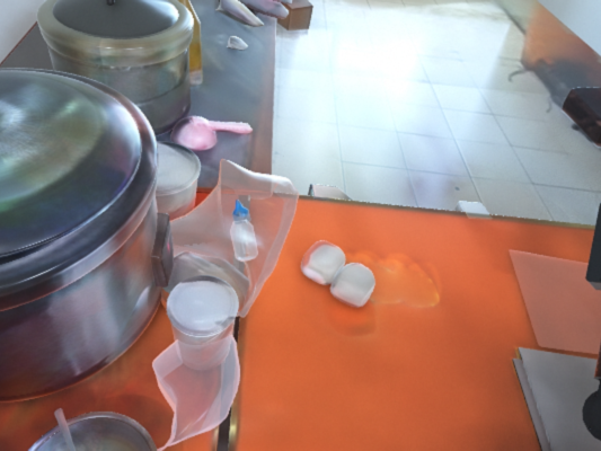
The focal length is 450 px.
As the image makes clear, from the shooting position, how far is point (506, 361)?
0.88m

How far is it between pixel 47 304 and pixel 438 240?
835mm

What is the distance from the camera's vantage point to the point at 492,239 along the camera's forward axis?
1.11 m

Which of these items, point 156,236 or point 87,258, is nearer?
point 87,258

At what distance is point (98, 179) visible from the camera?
1.917ft

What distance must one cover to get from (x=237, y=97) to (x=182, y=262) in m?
0.72

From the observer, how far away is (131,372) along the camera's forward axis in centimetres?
76.2

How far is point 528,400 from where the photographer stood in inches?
32.27

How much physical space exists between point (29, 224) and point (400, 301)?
0.69m

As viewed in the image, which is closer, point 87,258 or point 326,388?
point 87,258

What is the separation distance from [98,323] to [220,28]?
1394 millimetres

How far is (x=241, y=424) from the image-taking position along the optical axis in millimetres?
714

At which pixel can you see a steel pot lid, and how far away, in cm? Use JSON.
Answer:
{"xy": [32, 192], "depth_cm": 53.5}

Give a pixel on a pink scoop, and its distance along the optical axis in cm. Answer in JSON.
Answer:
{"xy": [195, 136], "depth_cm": 115.5}

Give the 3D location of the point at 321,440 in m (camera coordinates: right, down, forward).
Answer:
(0.034, 0.344, 0.717)

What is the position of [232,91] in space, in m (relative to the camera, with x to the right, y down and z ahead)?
(-0.215, -0.424, 1.409)

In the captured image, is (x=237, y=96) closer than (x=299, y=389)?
No

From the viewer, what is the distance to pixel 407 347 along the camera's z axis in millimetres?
862

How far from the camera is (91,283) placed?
1.983 ft

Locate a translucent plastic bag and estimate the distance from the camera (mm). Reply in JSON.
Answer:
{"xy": [208, 397], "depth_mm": 649}
